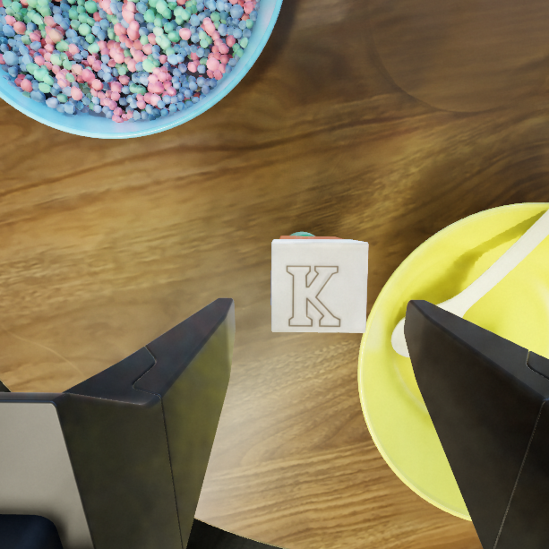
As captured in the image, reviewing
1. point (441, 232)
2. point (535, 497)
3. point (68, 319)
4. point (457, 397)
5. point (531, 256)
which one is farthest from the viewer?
point (68, 319)

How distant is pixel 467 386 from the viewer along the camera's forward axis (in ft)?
0.26

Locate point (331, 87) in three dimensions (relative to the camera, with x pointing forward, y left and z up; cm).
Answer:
(26.5, -3.6, 11.9)

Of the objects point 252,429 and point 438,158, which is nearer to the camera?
point 438,158

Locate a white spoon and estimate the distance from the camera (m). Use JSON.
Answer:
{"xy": [471, 295], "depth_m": 0.237}

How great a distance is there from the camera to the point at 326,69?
0.26m

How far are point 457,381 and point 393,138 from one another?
218 millimetres

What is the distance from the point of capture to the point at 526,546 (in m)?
0.07

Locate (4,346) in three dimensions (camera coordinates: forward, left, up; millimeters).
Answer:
(289, 187, -50)

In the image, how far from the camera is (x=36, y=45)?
221 millimetres

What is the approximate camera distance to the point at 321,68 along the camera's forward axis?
26.4 cm

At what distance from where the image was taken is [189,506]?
78mm

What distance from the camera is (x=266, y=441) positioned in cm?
29.2

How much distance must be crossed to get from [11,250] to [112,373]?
0.866 ft

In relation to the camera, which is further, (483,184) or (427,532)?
(427,532)

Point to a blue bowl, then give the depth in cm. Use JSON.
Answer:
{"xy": [96, 124], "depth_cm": 22.0}

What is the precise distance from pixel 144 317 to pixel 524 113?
0.28 m

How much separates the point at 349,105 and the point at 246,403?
21.0 centimetres

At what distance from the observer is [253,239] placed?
0.28 metres
